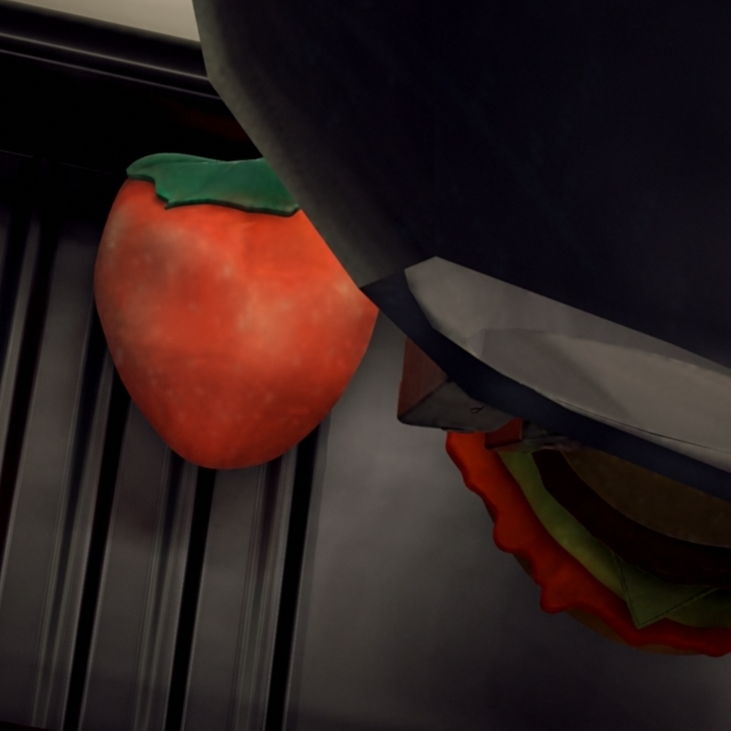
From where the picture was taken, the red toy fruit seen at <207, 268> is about 555 mm away.
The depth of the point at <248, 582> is 582 mm.
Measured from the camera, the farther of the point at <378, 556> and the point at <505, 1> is the point at <378, 556>.
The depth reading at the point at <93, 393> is 590 mm.
